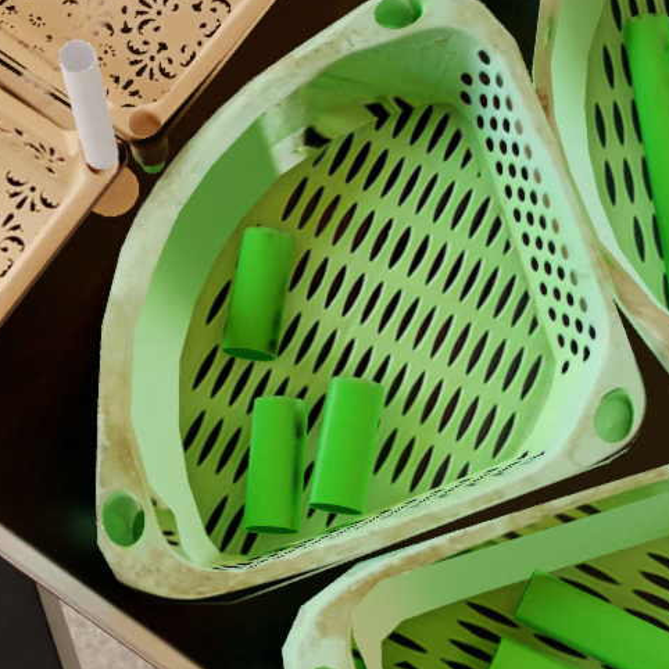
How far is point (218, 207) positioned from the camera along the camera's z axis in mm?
1005

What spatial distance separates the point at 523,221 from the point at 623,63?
134mm

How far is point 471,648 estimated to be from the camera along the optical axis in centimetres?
95.2

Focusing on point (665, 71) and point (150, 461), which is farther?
point (665, 71)

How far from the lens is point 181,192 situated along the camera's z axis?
3.201 ft

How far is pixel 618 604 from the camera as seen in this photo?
962mm

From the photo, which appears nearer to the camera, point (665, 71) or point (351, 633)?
point (351, 633)

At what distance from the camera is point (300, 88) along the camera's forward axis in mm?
998

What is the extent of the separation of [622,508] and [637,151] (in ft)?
0.79

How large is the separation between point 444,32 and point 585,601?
0.34 meters

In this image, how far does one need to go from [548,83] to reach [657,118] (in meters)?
0.08

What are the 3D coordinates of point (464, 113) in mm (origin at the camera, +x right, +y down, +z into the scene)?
(79, -135, 1054)

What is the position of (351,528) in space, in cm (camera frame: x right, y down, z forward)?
(0.9, 10.5, 93.5)

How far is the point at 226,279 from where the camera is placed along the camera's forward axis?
1017 mm

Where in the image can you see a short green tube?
[343, 419]

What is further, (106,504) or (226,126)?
(226,126)

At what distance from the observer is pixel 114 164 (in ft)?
3.23

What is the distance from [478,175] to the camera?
1.04m
